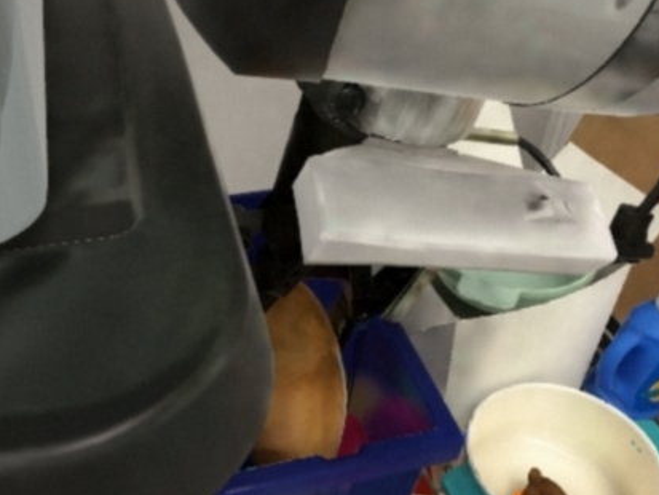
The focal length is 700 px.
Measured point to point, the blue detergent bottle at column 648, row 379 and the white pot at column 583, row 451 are 7.0 centimetres apart.
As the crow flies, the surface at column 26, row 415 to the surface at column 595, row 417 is 43.3 centimetres.
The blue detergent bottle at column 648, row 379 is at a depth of 52.7 centimetres.
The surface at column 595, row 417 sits 51.0 centimetres from the camera.
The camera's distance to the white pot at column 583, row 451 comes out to 53.0 centimetres.
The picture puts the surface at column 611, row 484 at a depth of 51.3 centimetres.
